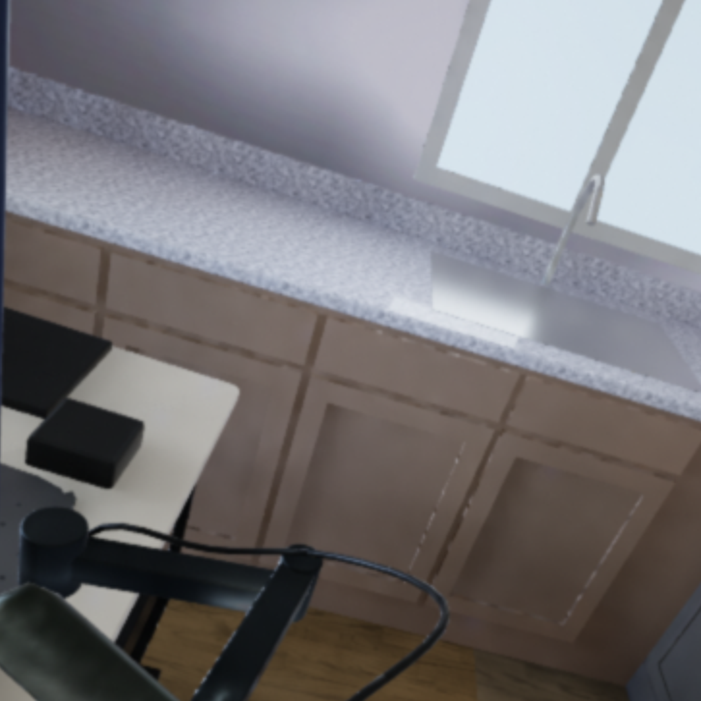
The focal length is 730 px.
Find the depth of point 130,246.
1.61 metres
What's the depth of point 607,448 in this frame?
1.70 metres
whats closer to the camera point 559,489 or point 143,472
Point 143,472
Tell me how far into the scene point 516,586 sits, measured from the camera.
1.91 metres
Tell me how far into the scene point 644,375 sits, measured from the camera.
1.72 metres
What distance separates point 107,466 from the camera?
0.97 metres
